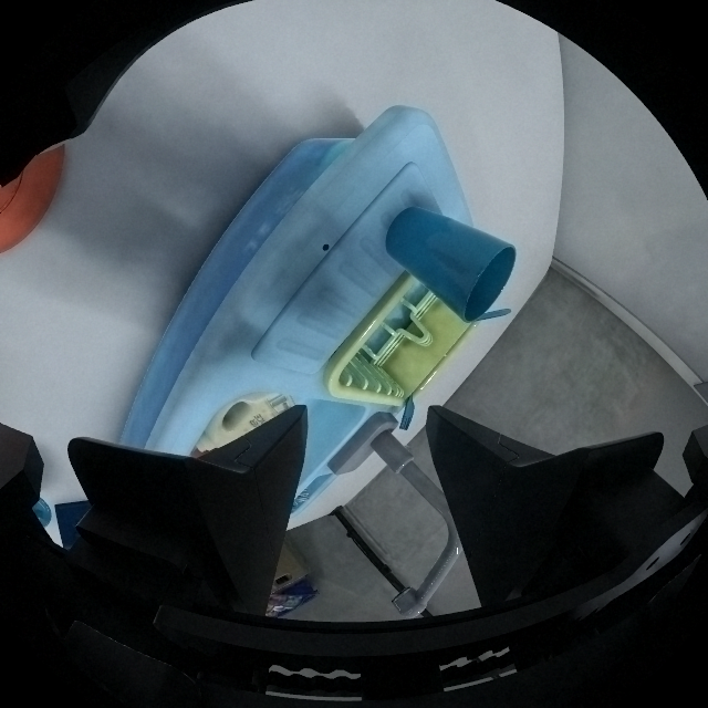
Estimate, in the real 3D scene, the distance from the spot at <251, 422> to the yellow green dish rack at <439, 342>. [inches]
That's roughly 7.7 in.
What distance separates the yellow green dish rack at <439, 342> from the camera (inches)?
Its depth is about 11.9 in.
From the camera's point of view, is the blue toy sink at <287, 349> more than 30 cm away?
No.
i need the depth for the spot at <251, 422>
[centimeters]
I'd say 22.8 cm.
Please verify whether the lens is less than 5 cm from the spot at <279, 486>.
No.
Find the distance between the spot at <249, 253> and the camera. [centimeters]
Approximately 14.4 cm.
